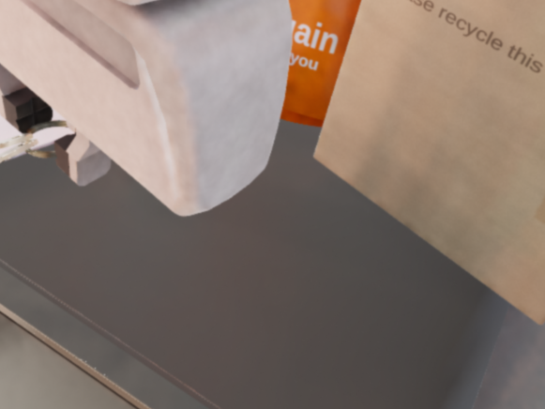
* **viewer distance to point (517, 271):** 341 mm
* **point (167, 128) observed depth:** 172 mm
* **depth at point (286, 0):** 180 mm
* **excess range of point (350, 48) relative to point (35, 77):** 137 mm
